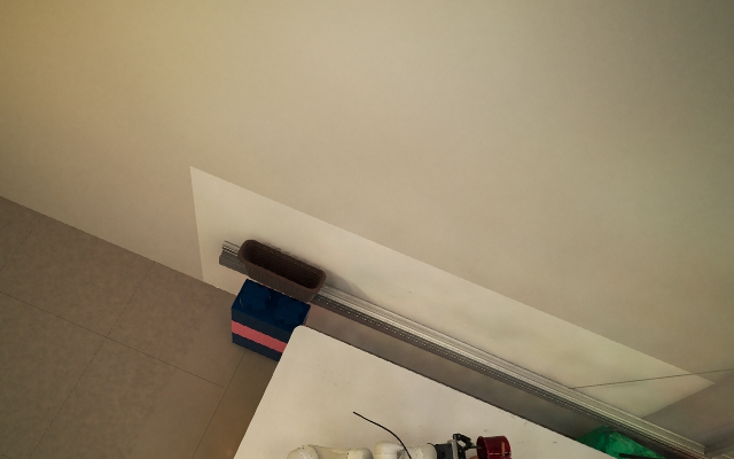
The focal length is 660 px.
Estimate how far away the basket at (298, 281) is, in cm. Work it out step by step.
Actual size ≈ 35.6 cm
Opposite edges: (238, 252), (320, 290)
Size in pixels = √((320 − 238)² + (290 − 252)²) = 90 px
Distance = focal length × actual size ÷ size in pixels = 660 × 35.6 ÷ 90 = 261.1 cm
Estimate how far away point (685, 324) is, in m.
2.055
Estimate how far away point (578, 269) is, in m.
2.022
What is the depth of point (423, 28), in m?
1.494
